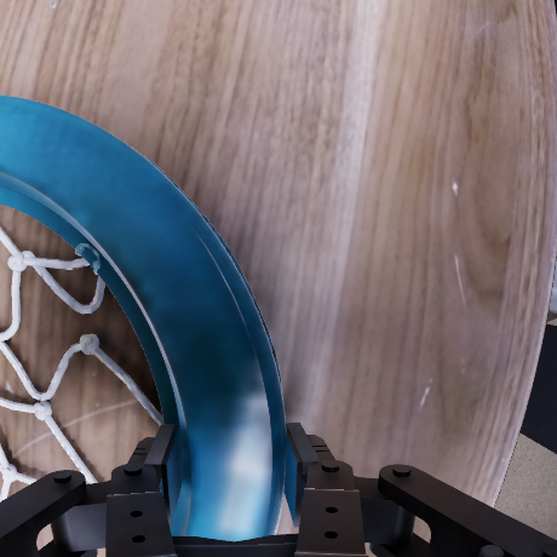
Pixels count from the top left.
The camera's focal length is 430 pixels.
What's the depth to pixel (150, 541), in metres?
Approx. 0.063 m.

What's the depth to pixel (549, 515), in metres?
Approx. 1.189 m.

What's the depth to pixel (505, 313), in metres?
Approx. 0.183 m.

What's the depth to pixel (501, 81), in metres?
Approx. 0.182 m.

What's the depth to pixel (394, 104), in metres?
Approx. 0.175 m.

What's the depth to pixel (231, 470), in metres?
Approx. 0.128 m.

